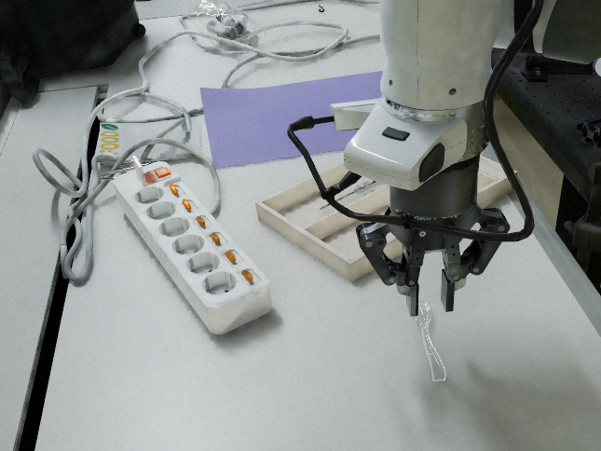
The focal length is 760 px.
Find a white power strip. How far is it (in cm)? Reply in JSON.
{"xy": [156, 211], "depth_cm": 94.7}
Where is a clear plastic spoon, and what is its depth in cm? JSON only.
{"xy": [424, 310], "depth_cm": 81.8}
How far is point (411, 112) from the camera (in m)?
0.57
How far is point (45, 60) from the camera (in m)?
1.39
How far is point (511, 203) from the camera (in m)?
0.98
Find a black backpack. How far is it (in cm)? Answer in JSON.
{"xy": [49, 20], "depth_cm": 134.3}
